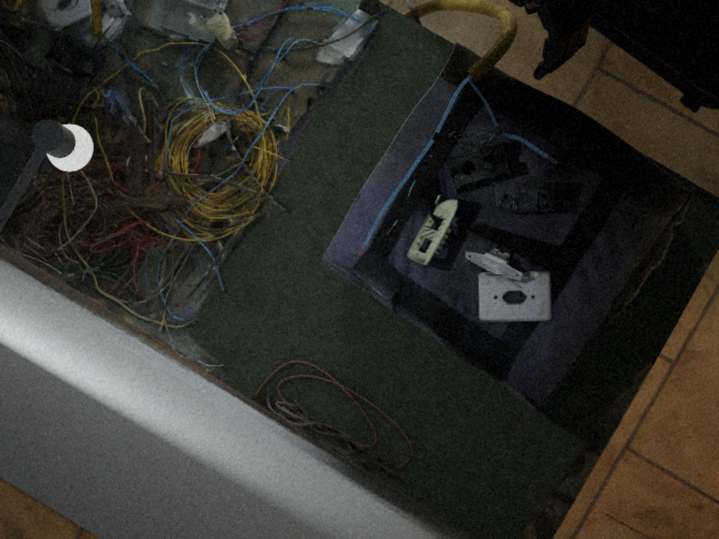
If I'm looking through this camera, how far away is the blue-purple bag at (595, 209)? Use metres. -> 3.0
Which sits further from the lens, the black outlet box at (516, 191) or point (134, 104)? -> point (134, 104)
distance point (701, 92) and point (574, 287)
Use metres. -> 1.0
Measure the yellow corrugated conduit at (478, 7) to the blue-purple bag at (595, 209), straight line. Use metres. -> 0.5
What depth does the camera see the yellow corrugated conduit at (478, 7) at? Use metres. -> 3.2
